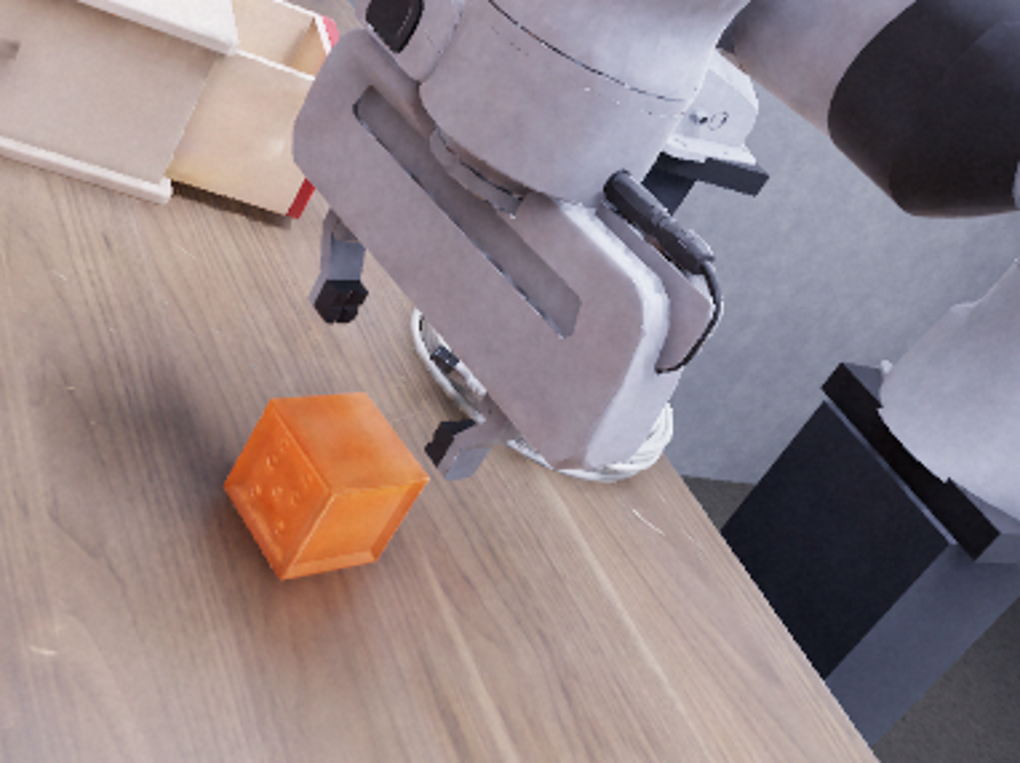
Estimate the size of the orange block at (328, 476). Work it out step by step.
Physical size ~ 7.3 cm
Endpoints: (253, 533), (392, 429)
Size in the image = sqrt((392 - 253)**2 + (533 - 429)**2) = 174 px
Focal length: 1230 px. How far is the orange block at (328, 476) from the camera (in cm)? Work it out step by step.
Depth = focal length * physical size / size in the image = 1230 * 7.3 / 174 = 51.6 cm
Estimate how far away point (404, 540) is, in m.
0.561
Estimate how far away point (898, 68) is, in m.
0.386
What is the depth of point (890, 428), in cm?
87.6
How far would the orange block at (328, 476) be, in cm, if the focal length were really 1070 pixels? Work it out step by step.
Depth = focal length * physical size / size in the image = 1070 * 7.3 / 174 = 44.9 cm
